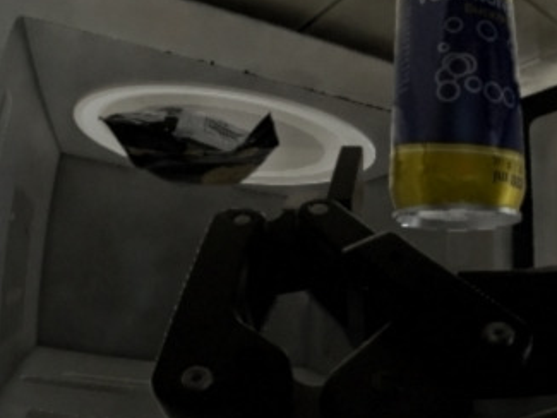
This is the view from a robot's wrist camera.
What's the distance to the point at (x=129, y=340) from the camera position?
55.6 cm

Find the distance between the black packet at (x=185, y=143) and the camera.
29.8 cm

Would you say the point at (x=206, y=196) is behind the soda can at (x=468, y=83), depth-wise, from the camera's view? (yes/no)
yes

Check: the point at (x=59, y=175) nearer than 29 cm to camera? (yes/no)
no

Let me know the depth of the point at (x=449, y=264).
37.9 cm

